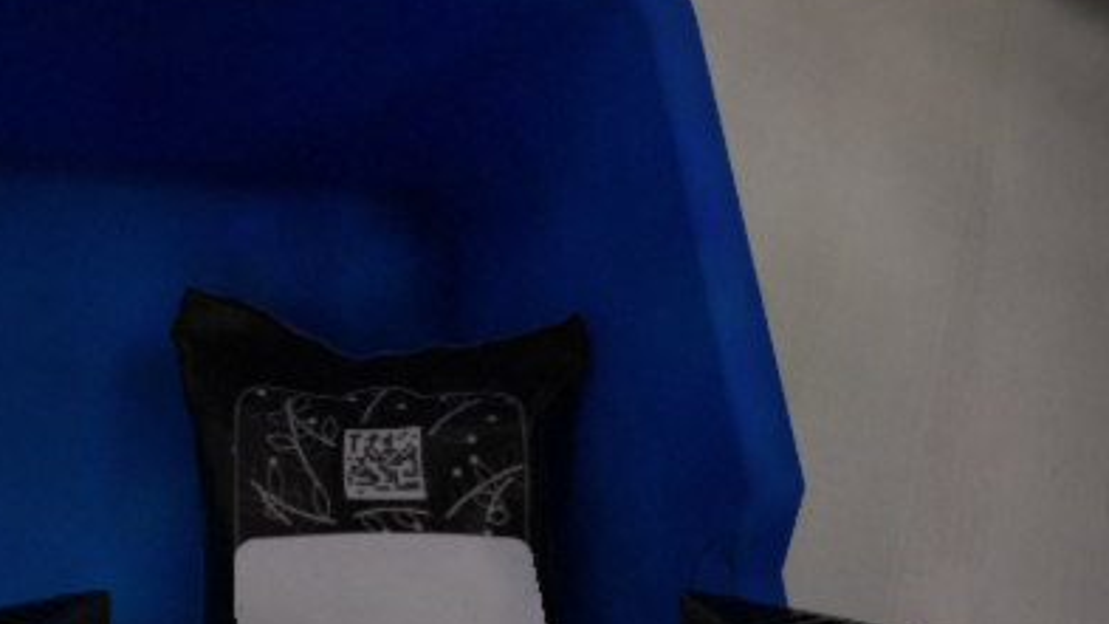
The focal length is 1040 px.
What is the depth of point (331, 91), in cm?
22.0
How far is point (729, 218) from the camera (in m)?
0.183
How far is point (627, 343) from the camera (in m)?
0.194
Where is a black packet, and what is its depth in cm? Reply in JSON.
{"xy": [371, 495], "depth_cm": 18.4}
